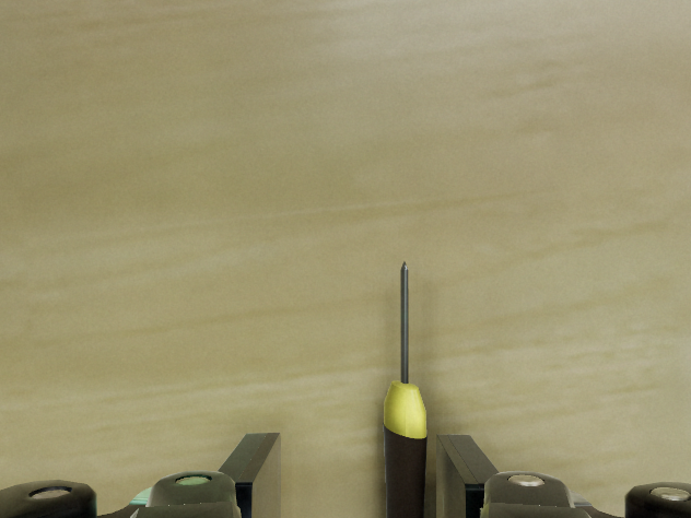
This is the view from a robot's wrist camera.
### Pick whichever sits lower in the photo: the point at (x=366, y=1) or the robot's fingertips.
the robot's fingertips

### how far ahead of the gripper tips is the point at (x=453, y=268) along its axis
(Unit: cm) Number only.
1.4

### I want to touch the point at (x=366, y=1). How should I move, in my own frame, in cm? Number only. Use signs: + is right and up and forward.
0.2, 10.8, 1.3

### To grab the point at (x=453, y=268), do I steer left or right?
right

